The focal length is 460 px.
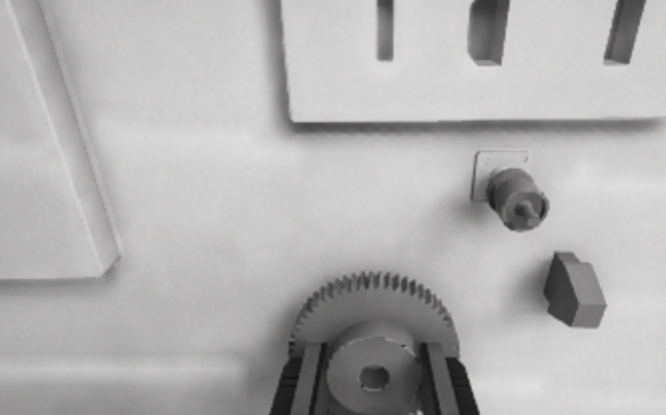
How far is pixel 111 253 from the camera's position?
15.9cm

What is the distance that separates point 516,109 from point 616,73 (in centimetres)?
2.9

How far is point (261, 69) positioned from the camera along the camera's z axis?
138 mm

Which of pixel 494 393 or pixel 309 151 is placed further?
pixel 494 393

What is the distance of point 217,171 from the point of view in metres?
0.151

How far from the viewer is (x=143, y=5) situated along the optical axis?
0.132 meters

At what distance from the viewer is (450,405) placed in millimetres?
122

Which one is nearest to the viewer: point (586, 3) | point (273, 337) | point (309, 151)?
point (586, 3)

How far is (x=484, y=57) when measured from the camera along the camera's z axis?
136 millimetres

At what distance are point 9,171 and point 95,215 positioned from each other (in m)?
0.024

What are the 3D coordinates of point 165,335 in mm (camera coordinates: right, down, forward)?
(-64, 51, 181)

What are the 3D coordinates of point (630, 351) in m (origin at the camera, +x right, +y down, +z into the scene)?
(0.126, 0.061, 0.177)

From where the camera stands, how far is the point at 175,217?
159 mm

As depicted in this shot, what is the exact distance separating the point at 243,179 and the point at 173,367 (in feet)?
0.296

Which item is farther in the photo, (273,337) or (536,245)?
(273,337)

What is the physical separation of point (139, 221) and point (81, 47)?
2.13 inches

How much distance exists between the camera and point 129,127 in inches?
5.77

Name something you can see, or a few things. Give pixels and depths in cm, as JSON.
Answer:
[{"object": "large gray gear", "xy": [394, 323], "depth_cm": 15.6}, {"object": "gray stepped cylinder", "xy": [516, 203], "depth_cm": 12.5}]
